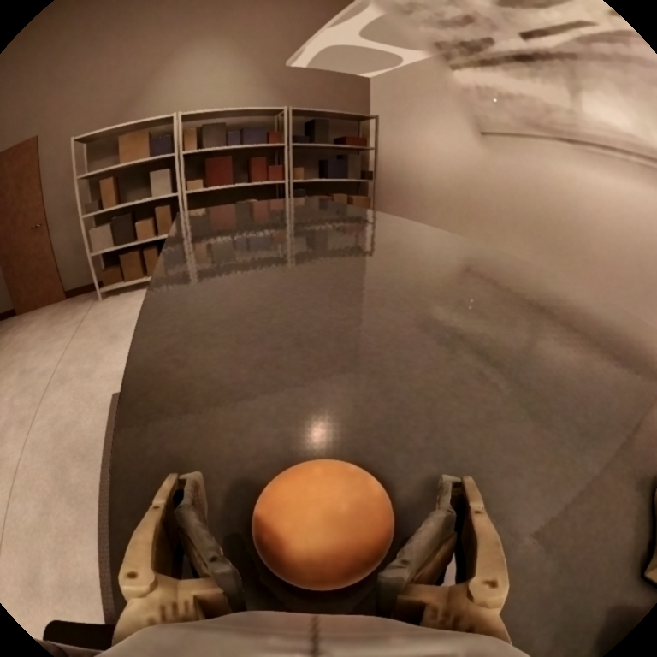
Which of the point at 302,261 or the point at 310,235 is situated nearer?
the point at 302,261

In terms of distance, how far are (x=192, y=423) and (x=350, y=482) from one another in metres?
0.156

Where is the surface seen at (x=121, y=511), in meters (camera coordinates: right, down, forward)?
(-0.138, 0.122, 0.136)

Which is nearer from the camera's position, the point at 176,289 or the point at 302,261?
the point at 176,289

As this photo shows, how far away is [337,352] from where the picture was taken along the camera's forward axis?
11.94 inches

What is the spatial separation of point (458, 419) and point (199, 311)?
0.343 meters

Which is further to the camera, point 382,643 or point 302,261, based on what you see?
point 302,261

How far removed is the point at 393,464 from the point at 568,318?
1.358 ft

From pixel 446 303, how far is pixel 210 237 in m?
0.697

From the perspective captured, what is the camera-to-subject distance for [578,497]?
0.444 ft

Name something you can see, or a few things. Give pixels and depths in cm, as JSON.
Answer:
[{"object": "orange ball", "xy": [337, 547], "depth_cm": 9.0}]

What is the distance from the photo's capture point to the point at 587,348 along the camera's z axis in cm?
30.0

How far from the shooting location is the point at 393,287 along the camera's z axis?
0.454 m

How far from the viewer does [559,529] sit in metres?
0.120

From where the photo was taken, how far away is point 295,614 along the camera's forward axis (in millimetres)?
39

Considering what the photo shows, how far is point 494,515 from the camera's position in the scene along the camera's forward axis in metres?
0.142

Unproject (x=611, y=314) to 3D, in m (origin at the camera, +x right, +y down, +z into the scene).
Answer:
(0.565, -0.028, 0.397)

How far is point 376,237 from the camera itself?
761 millimetres
